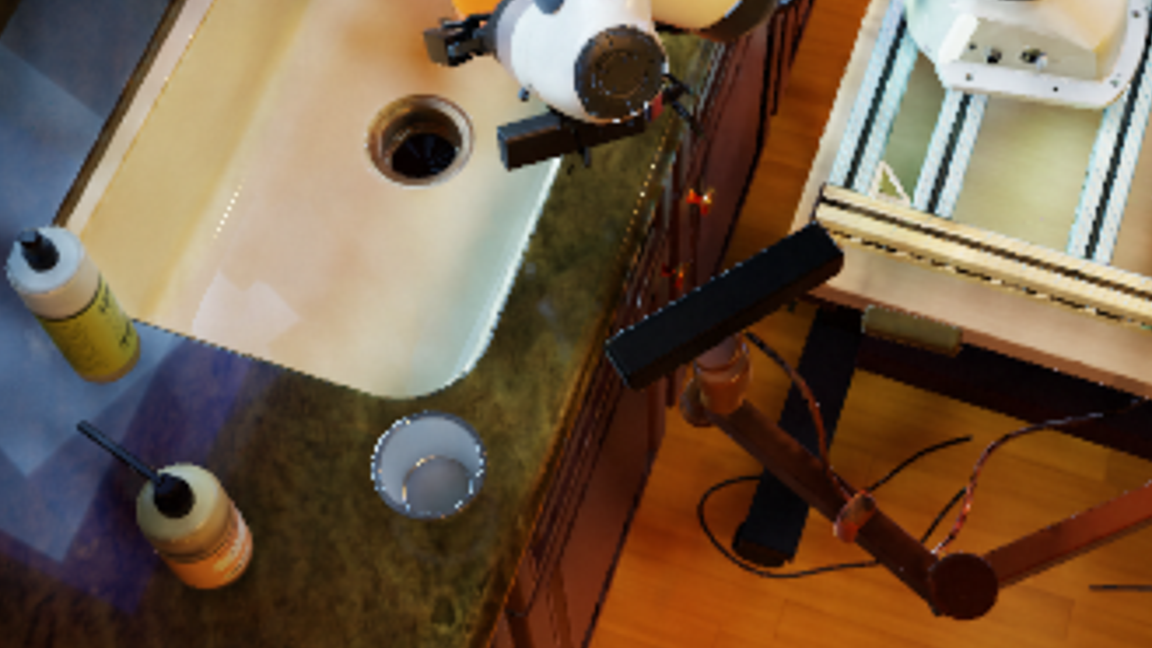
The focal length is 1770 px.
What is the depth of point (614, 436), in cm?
183.0
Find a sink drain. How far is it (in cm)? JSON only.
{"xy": [400, 131], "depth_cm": 190.8}
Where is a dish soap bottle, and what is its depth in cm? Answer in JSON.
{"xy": [78, 316], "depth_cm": 138.8}
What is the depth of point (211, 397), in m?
1.490
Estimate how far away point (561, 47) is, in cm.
126.0
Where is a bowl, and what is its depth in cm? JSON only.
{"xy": [425, 453], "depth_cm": 145.2}
